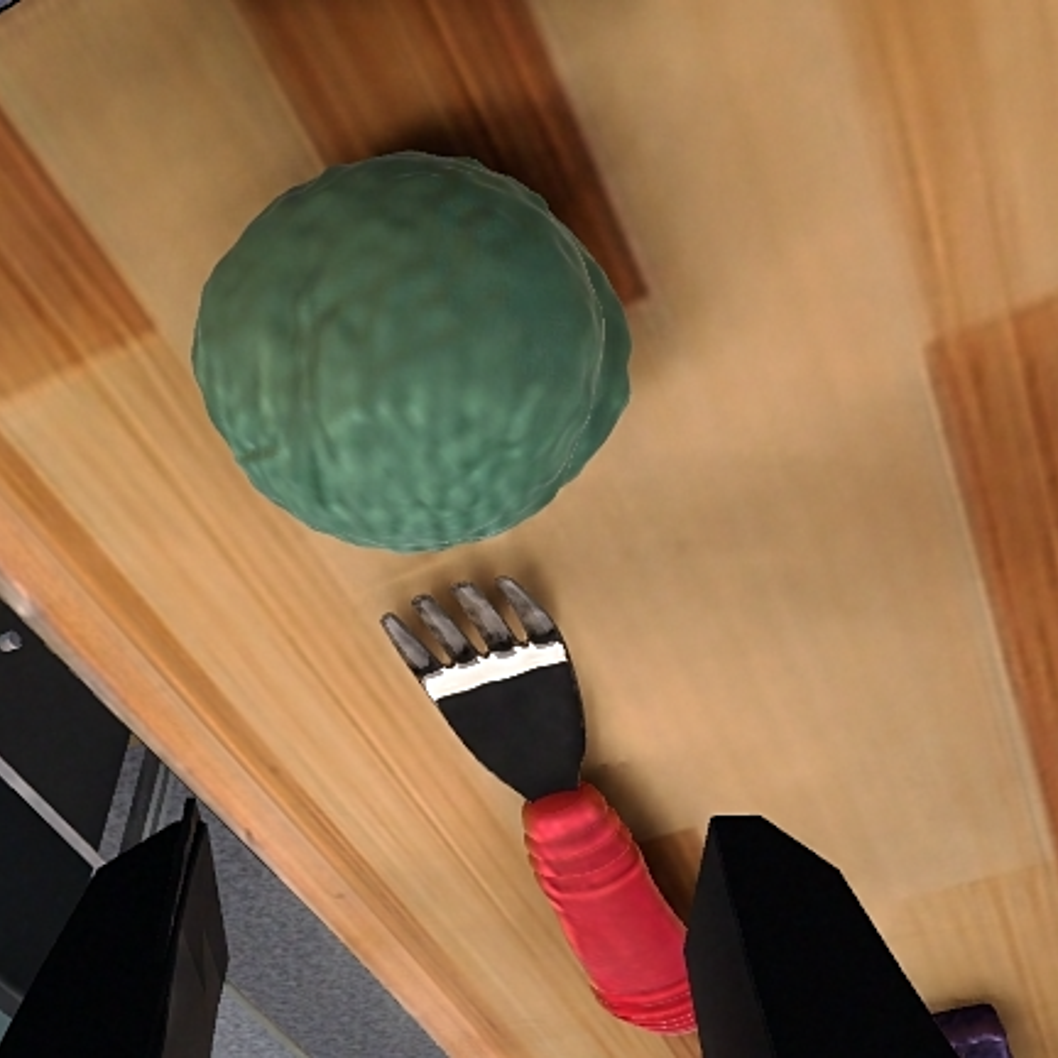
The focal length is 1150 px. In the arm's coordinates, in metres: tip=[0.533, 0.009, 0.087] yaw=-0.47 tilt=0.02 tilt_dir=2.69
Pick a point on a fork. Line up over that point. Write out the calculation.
Fork: pixel (537, 723)
Where the gripper would land: (457, 516)
Error right in the picture ≈ 0.016 m
Error up in the picture ≈ -0.042 m
Picture right, in the arm's axes = (cos(yaw), sin(yaw)) = (cos(-0.47), sin(-0.47)) = (0.892, -0.453)
Picture up, in the arm's axes = (-sin(yaw), cos(yaw)) = (0.453, 0.892)
Move = error right × picture right + error up × picture up = 0.016 × (0.892, -0.453) + (-0.042) × (0.453, 0.892) = (-0.005, -0.045) m
Goal = tip + move = (0.533, 0.009) + (-0.005, -0.045) = (0.528, -0.036) m
Distance to move = √((-0.005)² + (-0.045)²) = 0.045 m
Lined up before moving (within 0.02 m)? 0.045 ≥ 0.02, so no
